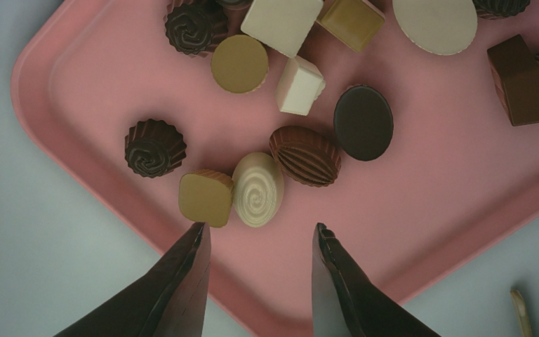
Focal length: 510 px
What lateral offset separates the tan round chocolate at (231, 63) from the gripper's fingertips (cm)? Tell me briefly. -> Looks like 2 centimetres to the left.
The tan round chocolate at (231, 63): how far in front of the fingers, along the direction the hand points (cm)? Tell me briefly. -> Approximately 10 centimetres.
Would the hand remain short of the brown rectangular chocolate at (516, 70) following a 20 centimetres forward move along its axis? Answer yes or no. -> No
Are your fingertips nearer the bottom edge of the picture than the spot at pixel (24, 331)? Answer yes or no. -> No.
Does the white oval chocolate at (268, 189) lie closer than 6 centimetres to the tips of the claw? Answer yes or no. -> No
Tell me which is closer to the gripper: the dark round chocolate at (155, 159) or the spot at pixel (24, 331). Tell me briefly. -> Looks like the dark round chocolate at (155, 159).
